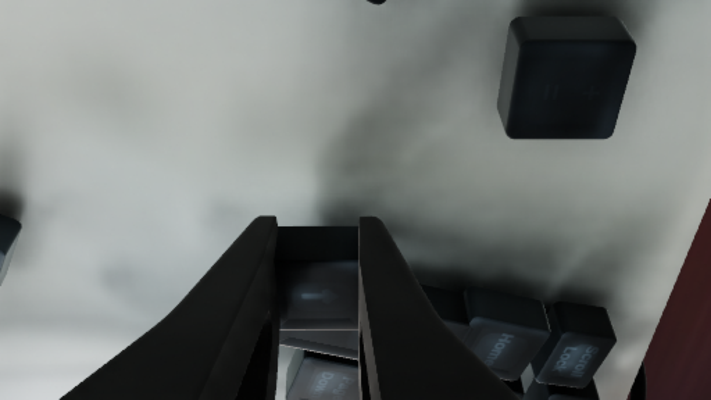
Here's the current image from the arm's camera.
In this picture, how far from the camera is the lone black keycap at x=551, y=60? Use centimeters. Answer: 9.5
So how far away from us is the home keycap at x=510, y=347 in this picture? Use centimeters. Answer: 13.2
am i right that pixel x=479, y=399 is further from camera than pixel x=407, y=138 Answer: no
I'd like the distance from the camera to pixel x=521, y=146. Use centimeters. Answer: 11.5
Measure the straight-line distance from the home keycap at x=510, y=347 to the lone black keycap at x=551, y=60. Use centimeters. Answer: 5.9
